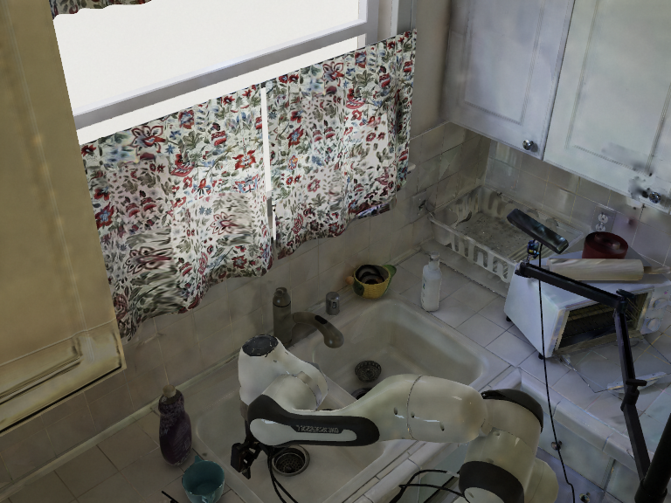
Looking at this photo, what's the depth of the white dish rack seen at (492, 213)?
A. 4.1 feet B. 2.0 feet C. 0.9 feet D. 8.7 feet
Answer:
D
Taking the floral curtain seen at (338, 103) as the reference, how far behind it is the sink strainer seen at (368, 375) in depth?
A. 2.8 feet B. 1.4 feet
Answer:
B
Is it the purple soap bottle seen at (174, 421) or the rolling pin seen at (594, 269) that's farther from the camera?
A. the rolling pin B. the purple soap bottle
Answer:
A
Tell me the distance between the camera and the white bottle seen at (433, 281).
A. 27.8 feet B. 14.3 feet C. 7.3 feet D. 54.2 feet
Answer:
C
How far from the camera would you say the cabinet door seen at (498, 87) is?
A. 6.9 feet B. 2.0 feet C. 3.8 feet
Answer:
A
